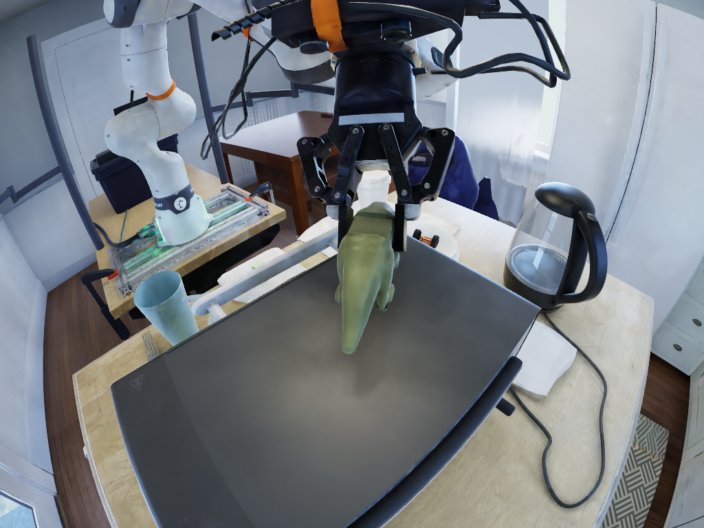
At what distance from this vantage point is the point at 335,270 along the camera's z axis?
0.312m

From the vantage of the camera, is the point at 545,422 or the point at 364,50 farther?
the point at 545,422

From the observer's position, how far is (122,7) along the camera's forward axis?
29.3 centimetres

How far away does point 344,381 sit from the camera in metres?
0.214

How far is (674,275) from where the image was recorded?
0.915m

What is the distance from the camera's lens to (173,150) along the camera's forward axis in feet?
3.749

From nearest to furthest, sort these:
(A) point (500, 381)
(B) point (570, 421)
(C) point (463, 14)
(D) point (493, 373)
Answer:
1. (C) point (463, 14)
2. (D) point (493, 373)
3. (A) point (500, 381)
4. (B) point (570, 421)

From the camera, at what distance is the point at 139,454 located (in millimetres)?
160

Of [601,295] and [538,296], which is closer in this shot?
[538,296]

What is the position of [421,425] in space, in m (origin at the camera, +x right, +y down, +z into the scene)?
(0.046, 0.106, 0.183)

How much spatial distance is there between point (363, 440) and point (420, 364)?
0.072m

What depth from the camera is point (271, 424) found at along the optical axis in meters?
0.188

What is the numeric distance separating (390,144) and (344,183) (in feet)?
0.162

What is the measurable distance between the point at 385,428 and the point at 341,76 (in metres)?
0.275

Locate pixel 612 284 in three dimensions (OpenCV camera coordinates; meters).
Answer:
(0.596, 0.048, 0.539)

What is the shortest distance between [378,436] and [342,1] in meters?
0.295

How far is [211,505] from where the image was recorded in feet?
0.457

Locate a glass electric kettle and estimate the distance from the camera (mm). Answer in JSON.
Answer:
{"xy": [532, 260], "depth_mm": 460}
